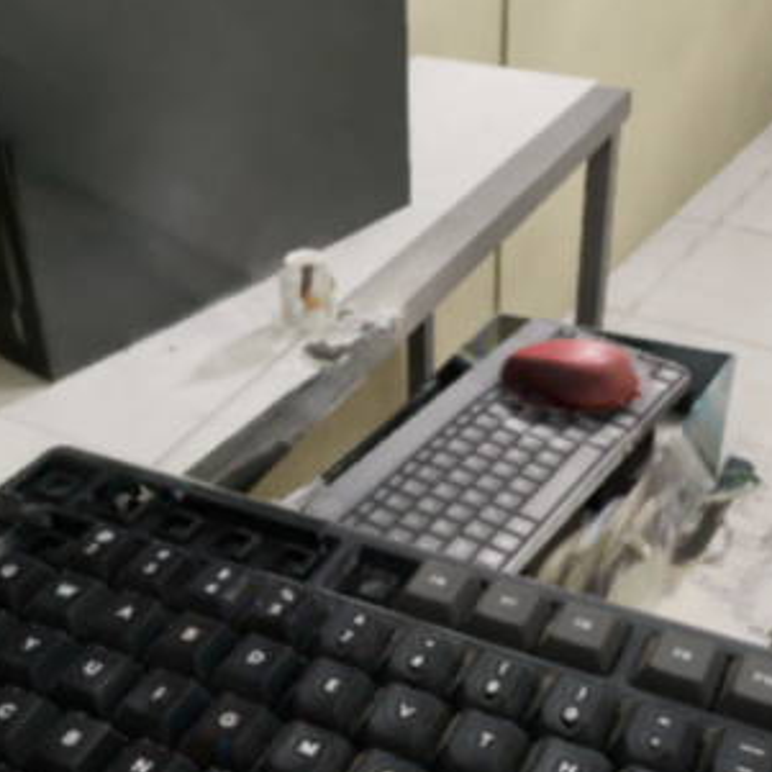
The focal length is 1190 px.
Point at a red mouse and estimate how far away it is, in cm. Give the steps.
Pixel: (598, 368)
Edge pixels: (500, 377), (648, 377)
Span in the image = 648 - 500 = 148 px
Real span ≈ 10.0 cm
Distance from the camera = focal length × real span / span in the image = 1190 × 10.0 / 148 = 80.4 cm
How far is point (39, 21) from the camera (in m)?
0.661
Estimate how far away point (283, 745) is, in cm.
26.1
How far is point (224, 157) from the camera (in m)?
0.802
